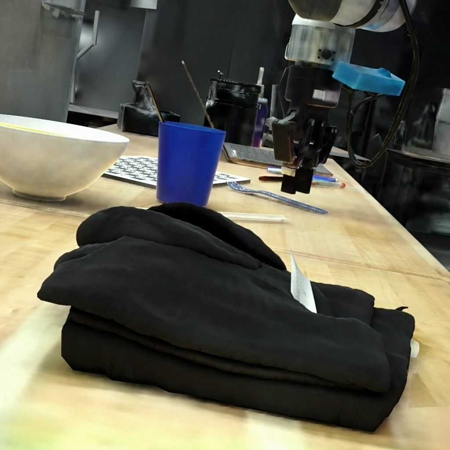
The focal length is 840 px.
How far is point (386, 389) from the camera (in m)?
0.400
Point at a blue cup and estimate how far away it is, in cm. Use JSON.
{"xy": [177, 174], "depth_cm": 99.7}
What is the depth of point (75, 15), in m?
2.284
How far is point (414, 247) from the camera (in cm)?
101.6
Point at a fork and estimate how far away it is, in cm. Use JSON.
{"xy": [311, 208], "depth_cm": 117.0}
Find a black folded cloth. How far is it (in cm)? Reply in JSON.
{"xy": [289, 331], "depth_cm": 42.6}
